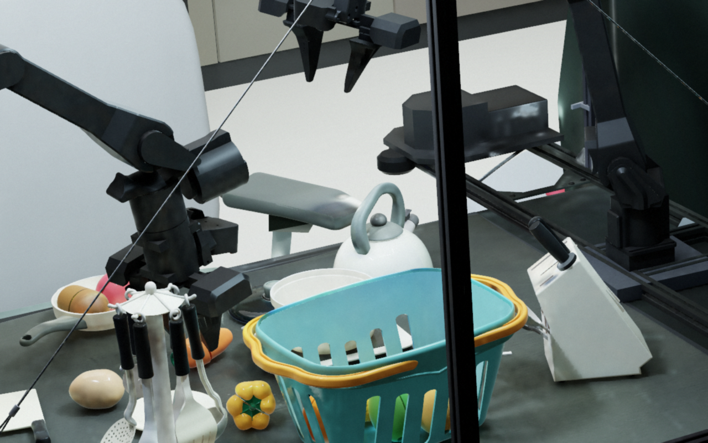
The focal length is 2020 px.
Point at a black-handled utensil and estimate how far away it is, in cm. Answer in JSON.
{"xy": [546, 241], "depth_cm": 209.7}
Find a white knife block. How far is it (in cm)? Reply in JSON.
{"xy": [613, 342], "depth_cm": 213.7}
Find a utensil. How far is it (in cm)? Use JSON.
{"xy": [125, 359], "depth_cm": 195.6}
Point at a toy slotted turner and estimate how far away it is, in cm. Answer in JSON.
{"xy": [196, 426], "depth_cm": 195.5}
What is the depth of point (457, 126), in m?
1.74
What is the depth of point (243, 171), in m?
2.19
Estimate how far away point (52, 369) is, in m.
2.28
